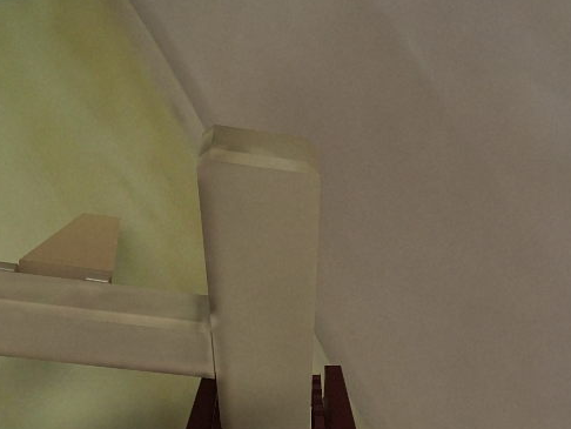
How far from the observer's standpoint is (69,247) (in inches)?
6.76

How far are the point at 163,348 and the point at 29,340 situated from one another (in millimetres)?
24

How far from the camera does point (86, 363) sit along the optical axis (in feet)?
0.43

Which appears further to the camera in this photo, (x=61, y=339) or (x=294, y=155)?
(x=61, y=339)

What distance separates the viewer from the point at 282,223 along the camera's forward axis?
0.11m

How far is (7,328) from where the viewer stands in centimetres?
12.5

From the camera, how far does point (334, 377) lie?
0.16 metres

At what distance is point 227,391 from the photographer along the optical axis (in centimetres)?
13.6

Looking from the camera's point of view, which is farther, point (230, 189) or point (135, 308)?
point (135, 308)

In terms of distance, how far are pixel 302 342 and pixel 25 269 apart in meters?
0.06

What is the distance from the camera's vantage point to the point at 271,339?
12.6 cm

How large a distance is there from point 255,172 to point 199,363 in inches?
1.79

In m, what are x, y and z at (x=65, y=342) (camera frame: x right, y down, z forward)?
(-0.040, 0.023, 0.127)

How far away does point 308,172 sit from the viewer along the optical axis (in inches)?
4.10

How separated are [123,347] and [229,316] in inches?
0.85

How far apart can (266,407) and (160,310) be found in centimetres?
3.0

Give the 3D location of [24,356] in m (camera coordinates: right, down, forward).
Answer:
(-0.048, 0.026, 0.130)

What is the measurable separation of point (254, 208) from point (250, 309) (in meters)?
0.02

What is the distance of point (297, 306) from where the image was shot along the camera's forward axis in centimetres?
12.1

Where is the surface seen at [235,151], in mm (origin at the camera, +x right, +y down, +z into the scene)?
(-7, -9, 105)
